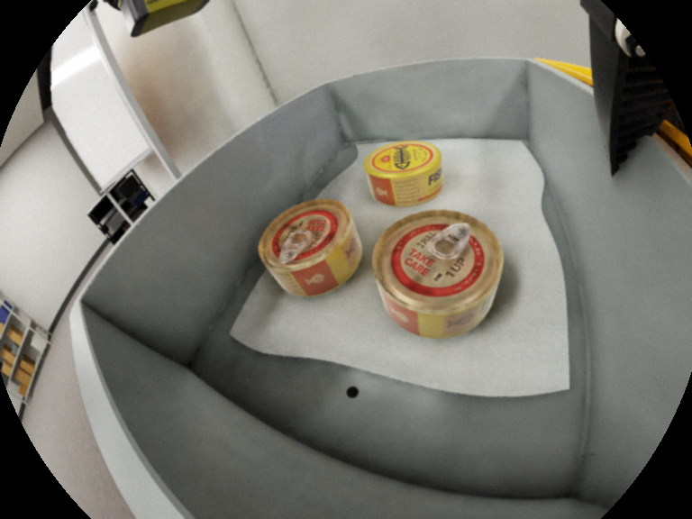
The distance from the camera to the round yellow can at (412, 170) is 19.1 cm.
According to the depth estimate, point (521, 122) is 23.0 cm from the camera.
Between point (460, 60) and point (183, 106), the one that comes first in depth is point (460, 60).
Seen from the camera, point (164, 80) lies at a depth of 66.0 cm.
